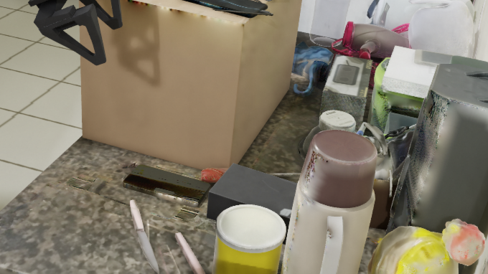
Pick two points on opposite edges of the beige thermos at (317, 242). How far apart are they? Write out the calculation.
Physical size ≈ 10.1 cm
Endpoints: (287, 236), (363, 251)
Size in pixels = √((363 − 287)² + (251 − 236)²) = 77 px
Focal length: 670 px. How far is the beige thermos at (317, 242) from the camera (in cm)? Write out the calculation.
Depth = focal length × physical size / size in pixels = 670 × 10.1 / 77 = 87.9 cm
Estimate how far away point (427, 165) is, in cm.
90.5
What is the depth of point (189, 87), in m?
1.188
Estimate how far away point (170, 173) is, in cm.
122.7
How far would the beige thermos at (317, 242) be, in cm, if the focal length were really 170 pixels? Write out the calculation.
Depth = focal length × physical size / size in pixels = 170 × 10.1 / 77 = 22.3 cm
